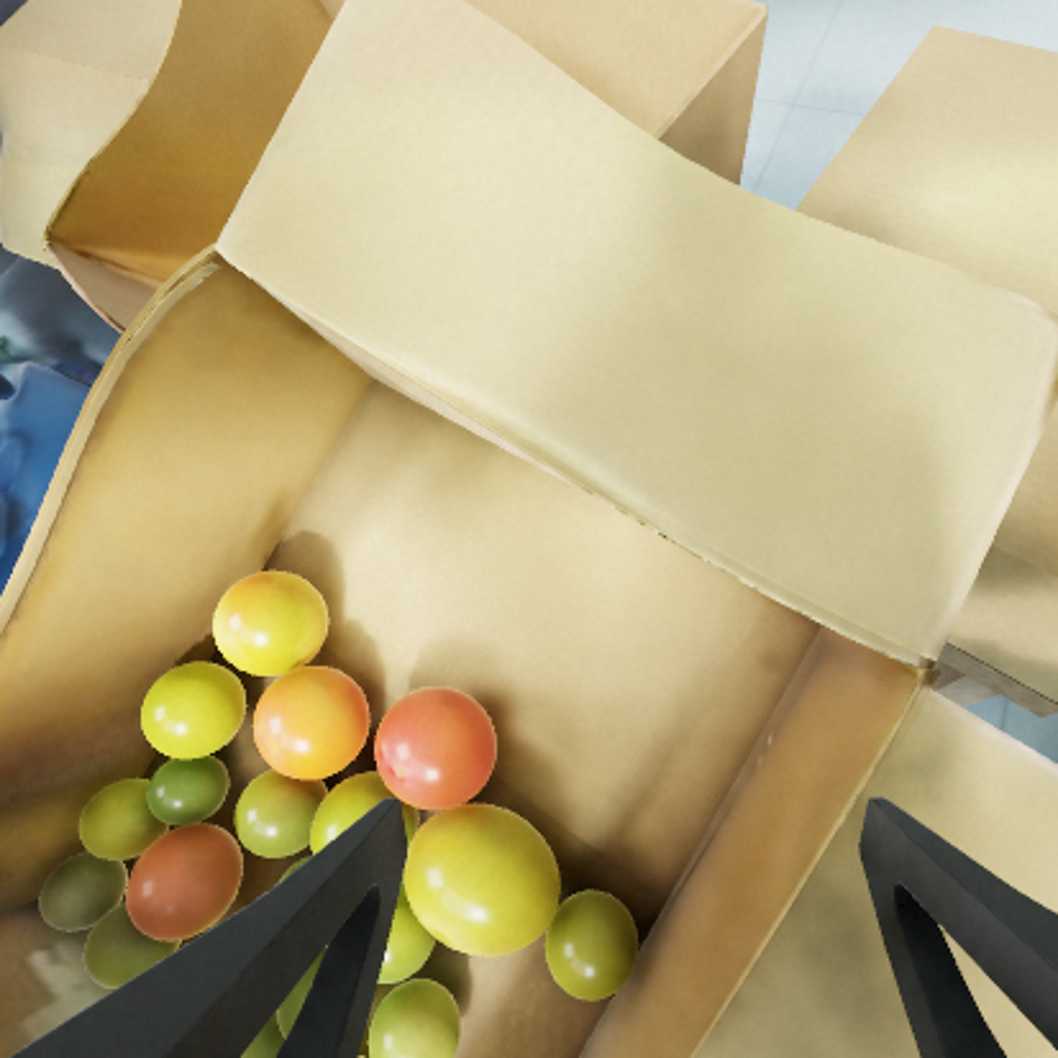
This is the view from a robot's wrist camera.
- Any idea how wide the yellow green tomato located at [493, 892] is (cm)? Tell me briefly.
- Looks like 6.1 centimeters.
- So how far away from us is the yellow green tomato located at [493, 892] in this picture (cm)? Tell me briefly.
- I'd say 23.6 centimeters.
